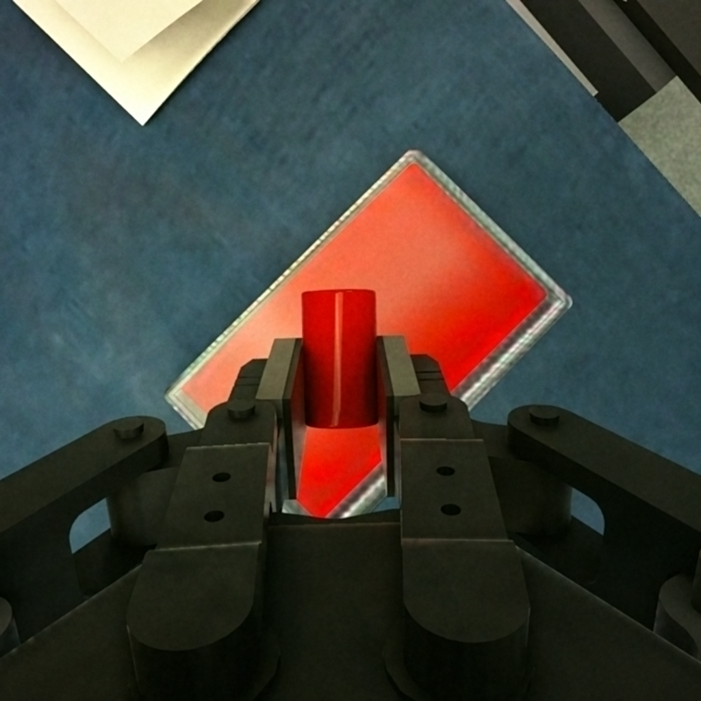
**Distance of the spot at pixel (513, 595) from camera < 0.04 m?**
no

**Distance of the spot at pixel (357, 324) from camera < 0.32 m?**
yes

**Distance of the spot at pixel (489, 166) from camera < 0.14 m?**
no

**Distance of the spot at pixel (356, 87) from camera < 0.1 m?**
no

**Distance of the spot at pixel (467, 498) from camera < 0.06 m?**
no

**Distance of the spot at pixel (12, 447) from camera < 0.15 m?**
no

